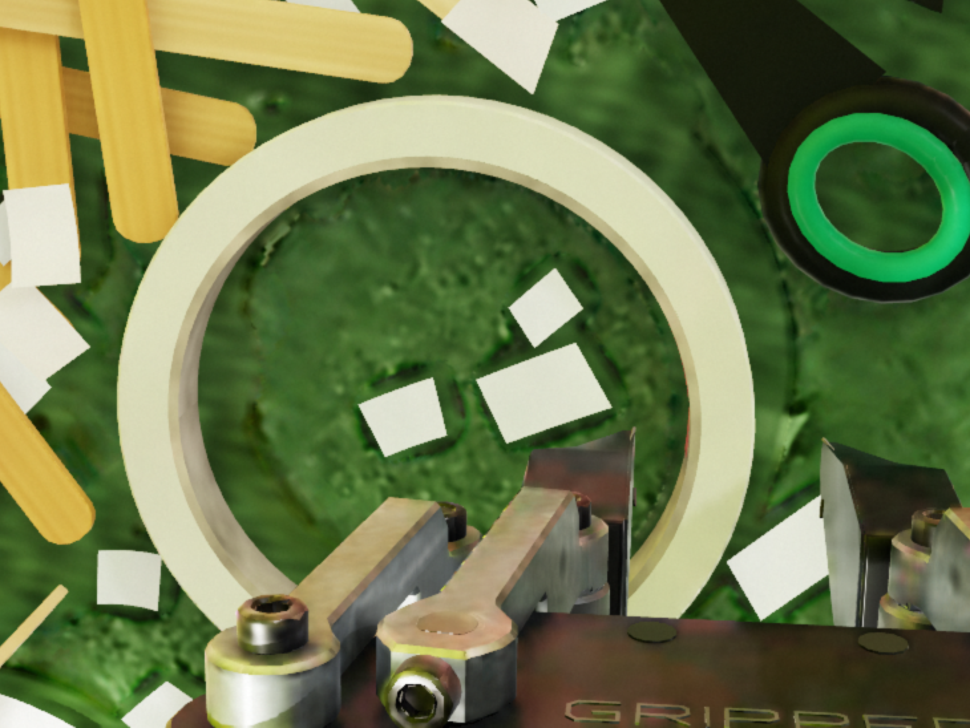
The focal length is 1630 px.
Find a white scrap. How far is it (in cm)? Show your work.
Pixel: (142, 587)
Opposite edges: (97, 577), (159, 581)
Size in the image = √((159 − 97)² + (581 − 577)²) = 62 px
True size ≈ 1.0 cm
Distance = focal length × true size / size in the image = 1630 × 1.0 / 62 = 26.3 cm
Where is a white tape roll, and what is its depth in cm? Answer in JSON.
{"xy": [528, 144], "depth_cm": 23.5}
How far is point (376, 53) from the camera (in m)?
0.24
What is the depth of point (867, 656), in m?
0.14
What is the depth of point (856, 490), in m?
0.19
